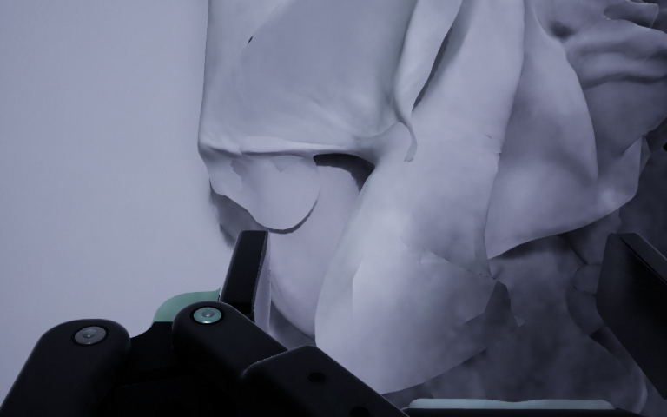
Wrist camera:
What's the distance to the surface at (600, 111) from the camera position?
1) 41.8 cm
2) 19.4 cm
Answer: 2
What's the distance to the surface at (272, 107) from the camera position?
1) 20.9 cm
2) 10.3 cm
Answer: 1
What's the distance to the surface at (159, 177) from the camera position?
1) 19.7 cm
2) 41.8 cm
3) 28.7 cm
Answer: 3
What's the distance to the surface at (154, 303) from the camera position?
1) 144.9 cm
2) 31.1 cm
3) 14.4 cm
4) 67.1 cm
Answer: 2
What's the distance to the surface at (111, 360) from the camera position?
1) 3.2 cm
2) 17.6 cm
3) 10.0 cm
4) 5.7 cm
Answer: 3
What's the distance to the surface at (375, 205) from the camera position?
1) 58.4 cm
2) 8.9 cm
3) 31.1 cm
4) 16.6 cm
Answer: 4
